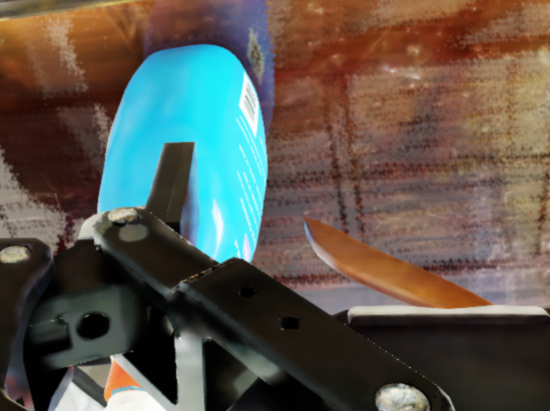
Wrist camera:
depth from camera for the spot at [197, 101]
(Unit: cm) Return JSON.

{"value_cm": 37.7}

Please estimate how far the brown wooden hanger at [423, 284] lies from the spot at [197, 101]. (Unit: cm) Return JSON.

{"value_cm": 15.9}

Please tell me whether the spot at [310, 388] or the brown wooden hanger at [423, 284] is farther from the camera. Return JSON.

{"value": "brown wooden hanger at [423, 284]"}

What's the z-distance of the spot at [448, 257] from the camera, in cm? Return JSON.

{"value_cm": 56.0}

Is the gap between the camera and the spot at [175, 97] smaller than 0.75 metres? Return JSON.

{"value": true}

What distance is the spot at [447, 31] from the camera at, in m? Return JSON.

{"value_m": 0.417}

